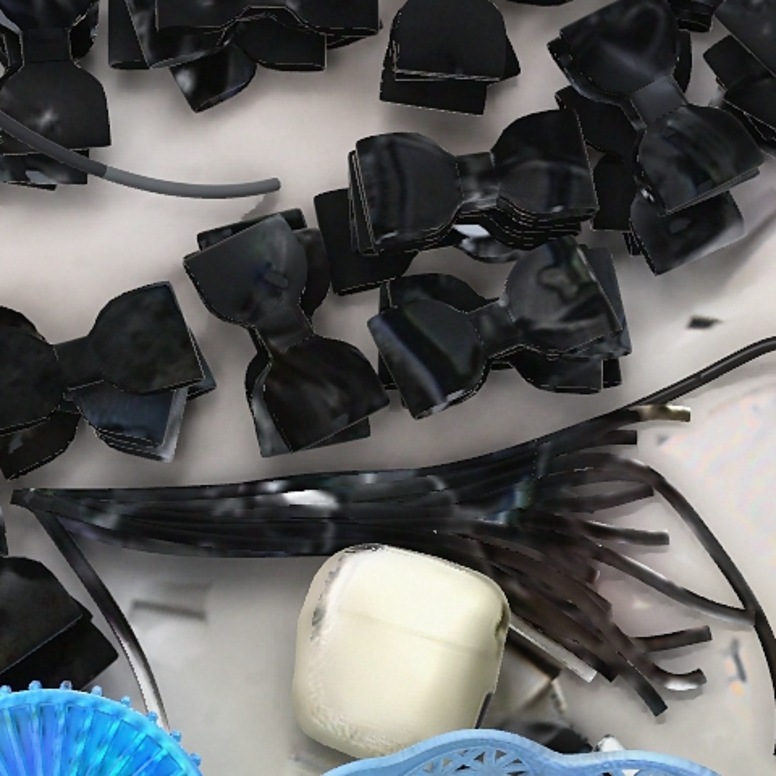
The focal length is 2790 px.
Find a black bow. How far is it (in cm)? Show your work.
Location: (553, 291)
Endpoints: (388, 371), (599, 281)
Size in pixels = √((599 - 388)² + (371 - 281)²) = 229 px
Physical size ≈ 6.6 cm
Distance = focal length · physical size / size in pixels = 2790 · 6.6 / 229 = 80.4 cm
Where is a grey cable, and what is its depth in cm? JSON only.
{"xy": [168, 188], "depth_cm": 80.0}
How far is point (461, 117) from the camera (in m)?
0.849
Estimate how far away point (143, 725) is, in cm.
69.7
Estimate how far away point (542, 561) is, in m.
0.802
